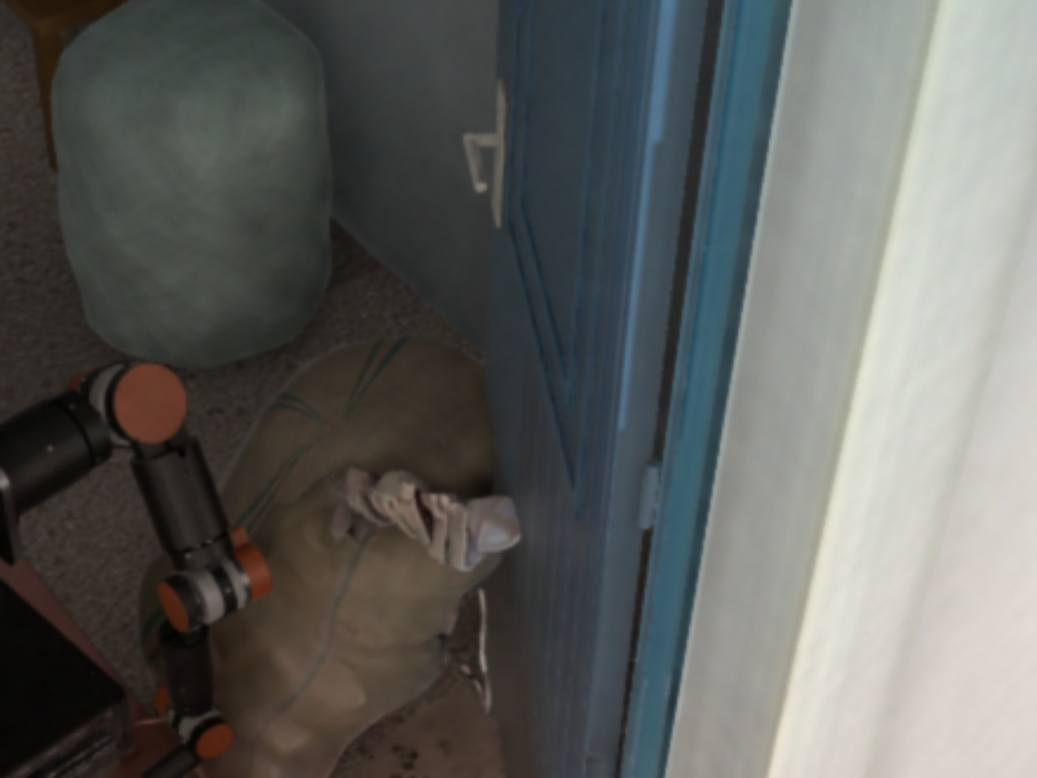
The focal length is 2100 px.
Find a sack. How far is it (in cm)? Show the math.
Location: (142, 198)
Endpoints: (58, 189), (331, 167)
Size in the image = √((331 − 58)² + (189 − 167)²) = 274 px
Actual size ≈ 52.2 cm
Distance from the camera = focal length × actual size / size in the image = 2100 × 52.2 / 274 = 400.1 cm
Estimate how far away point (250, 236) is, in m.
3.959
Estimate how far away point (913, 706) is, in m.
2.638
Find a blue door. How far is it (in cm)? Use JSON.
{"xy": [605, 168], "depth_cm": 222.1}
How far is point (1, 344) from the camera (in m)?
4.237
